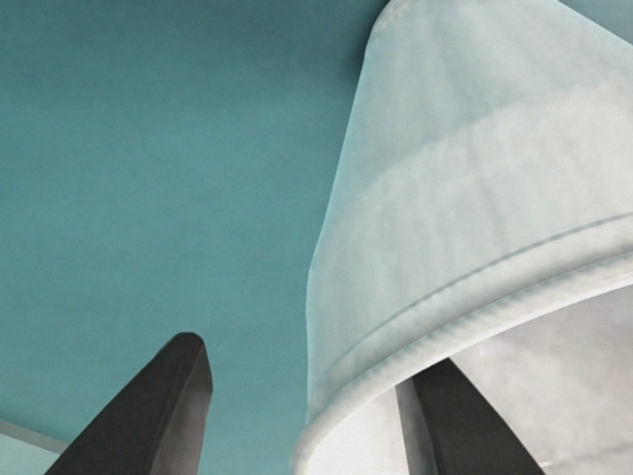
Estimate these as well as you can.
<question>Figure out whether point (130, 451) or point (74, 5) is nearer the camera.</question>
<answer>point (130, 451)</answer>
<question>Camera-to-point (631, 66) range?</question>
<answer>0.090 m</answer>
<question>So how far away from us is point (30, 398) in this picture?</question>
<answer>0.234 m</answer>
